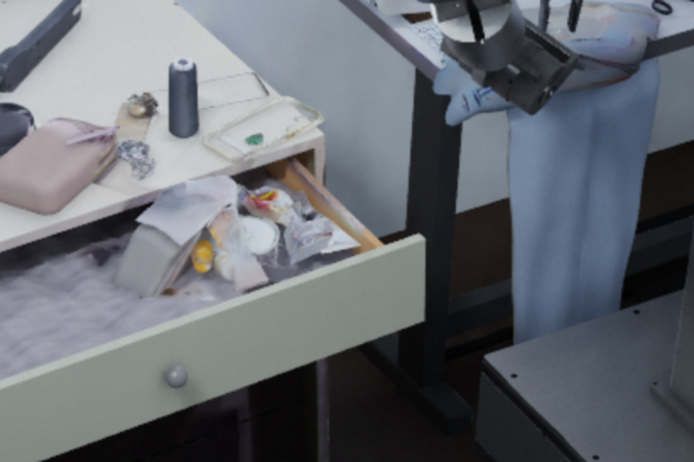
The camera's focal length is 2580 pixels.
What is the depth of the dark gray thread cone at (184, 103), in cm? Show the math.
True size ~ 11.5 cm
Edge pixels: (184, 57), (184, 137)
Size in the image = 137 - 57 = 80 px
Distance = focal length * true size / size in the image = 2580 * 11.5 / 80 = 370.9 cm
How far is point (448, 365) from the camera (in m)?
4.315
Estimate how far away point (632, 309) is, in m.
3.751
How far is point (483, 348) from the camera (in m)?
4.305
